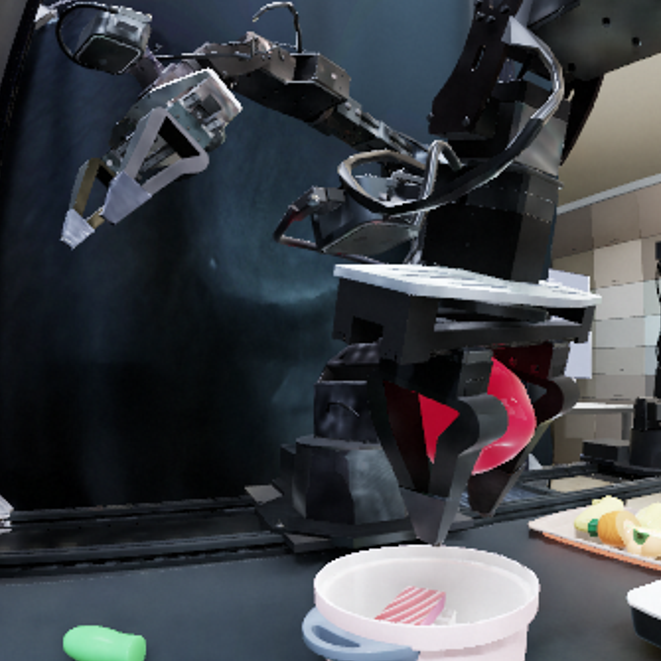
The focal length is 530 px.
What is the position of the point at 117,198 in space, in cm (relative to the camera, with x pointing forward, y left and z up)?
(31.8, 13.5, 8.8)

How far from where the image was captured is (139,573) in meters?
0.408

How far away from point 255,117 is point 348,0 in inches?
11.26

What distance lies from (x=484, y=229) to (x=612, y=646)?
24.9cm

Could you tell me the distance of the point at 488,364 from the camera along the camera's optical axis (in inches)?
7.35

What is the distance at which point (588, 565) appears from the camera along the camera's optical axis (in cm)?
38.0

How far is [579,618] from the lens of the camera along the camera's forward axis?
28.4cm

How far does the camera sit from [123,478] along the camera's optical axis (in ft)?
2.071

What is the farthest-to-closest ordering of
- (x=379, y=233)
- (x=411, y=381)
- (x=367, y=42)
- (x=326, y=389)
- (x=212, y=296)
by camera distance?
(x=367, y=42)
(x=212, y=296)
(x=326, y=389)
(x=379, y=233)
(x=411, y=381)

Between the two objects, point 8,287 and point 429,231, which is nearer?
point 429,231

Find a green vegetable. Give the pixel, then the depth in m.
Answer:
(109,650), 0.239 m

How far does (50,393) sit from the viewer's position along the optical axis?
0.584 meters

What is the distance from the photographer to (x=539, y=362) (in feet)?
0.745

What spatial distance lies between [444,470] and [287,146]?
2.081ft

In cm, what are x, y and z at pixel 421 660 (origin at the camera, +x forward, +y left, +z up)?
(19.0, -3.5, -13.7)

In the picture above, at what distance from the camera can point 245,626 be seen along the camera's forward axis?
307 mm

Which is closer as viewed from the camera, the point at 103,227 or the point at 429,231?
the point at 429,231

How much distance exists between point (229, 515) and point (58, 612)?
0.304 meters

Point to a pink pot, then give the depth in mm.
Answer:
[474, 579], 279 mm
